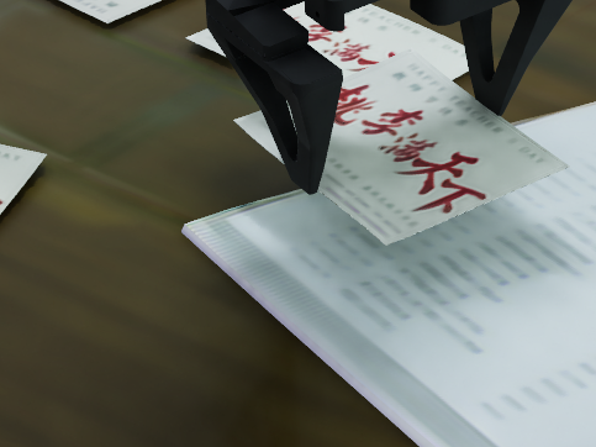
<question>Please verify whether the lens is less than 300 centimetres from the point at (x=458, y=322). Yes or no?</question>
<answer>yes</answer>
<question>Estimate the camera's range to the white greeting card at (x=420, y=140). Give it in centimetres.</question>
<answer>approx. 113.0 centimetres</answer>
<question>What distance is the point at (x=499, y=172) from the camera at, in centimetres?</question>
<answer>approx. 110.9 centimetres</answer>
<question>In this picture, how far from the camera is the point at (x=492, y=355), in centimetres?</question>
<answer>approx. 106.8 centimetres</answer>
<question>In this photo, does the point at (x=68, y=394) lie less than 60 centimetres from the point the shot was taken from? Yes or no?</question>
<answer>no</answer>
<question>Along the viewing direction, how far away is the point at (x=439, y=169), in centimetres?</question>
<answer>approx. 111.2 centimetres</answer>
<question>Say the depth of the point at (x=59, y=190). Give it in centimetres.</question>
<answer>approx. 116.1 centimetres</answer>
